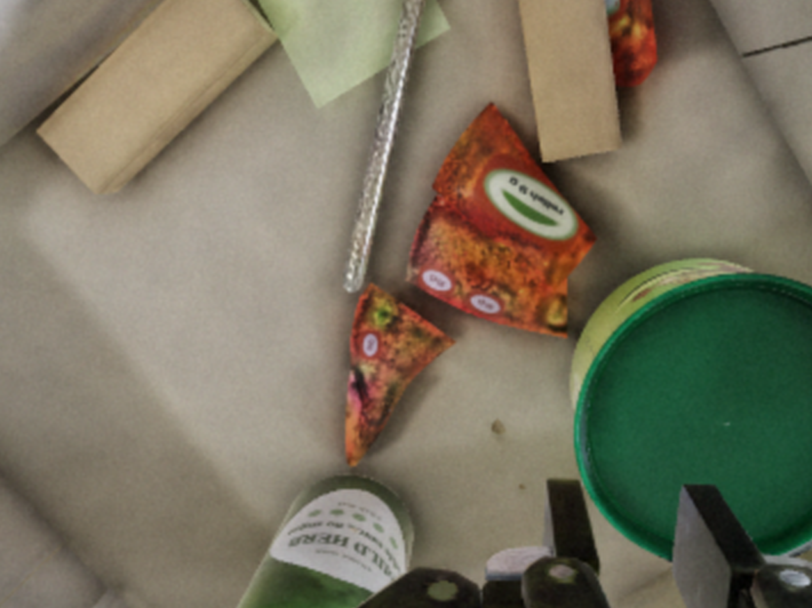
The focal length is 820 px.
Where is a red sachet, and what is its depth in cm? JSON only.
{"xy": [396, 350], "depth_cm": 28.6}
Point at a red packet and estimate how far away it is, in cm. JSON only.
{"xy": [495, 275], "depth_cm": 27.7}
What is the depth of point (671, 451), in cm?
23.5
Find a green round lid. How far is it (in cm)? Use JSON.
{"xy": [648, 419], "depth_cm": 23.2}
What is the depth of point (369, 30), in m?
0.258
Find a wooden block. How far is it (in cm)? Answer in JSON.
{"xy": [566, 120], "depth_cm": 25.4}
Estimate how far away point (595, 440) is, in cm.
23.4
